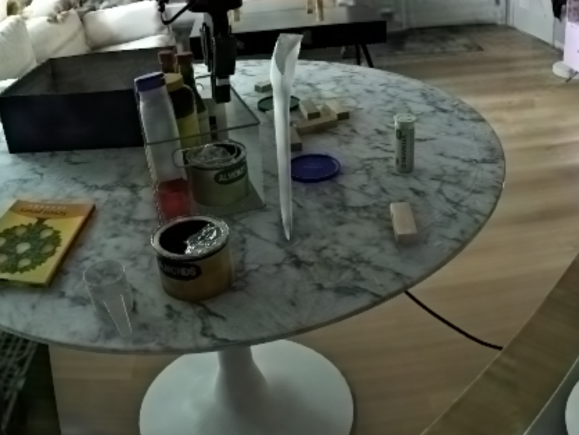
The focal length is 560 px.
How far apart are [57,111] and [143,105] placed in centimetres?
34.3

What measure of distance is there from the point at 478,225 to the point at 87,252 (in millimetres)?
501

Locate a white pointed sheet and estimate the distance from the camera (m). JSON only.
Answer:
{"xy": [277, 71], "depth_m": 0.555}

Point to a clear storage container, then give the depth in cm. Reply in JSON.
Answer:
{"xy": [234, 190], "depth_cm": 73.7}

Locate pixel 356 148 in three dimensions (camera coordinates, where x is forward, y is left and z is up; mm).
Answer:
(911, -111, 112)

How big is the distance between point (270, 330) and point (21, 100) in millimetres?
675

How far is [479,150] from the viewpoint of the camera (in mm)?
872

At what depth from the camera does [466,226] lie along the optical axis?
688 millimetres

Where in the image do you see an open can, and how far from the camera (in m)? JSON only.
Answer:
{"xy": [186, 281], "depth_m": 0.586}

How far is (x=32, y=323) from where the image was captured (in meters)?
0.571

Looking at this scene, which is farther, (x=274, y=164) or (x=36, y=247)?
(x=274, y=164)

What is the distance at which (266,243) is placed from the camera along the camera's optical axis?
693 millimetres

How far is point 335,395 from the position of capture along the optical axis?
1381 millimetres

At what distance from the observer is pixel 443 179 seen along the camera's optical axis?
79.9cm

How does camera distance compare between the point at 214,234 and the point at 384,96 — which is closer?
the point at 214,234

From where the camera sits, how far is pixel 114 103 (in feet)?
3.060

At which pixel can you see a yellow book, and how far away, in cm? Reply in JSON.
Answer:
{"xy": [39, 258], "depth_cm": 66.3}

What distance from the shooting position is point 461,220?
70.0 centimetres

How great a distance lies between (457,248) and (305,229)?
19.3 cm

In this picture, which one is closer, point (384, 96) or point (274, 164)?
point (274, 164)

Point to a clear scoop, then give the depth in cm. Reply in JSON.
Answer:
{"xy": [114, 283], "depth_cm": 55.8}

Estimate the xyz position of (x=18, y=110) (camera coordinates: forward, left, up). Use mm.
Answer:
(932, 501, 182)
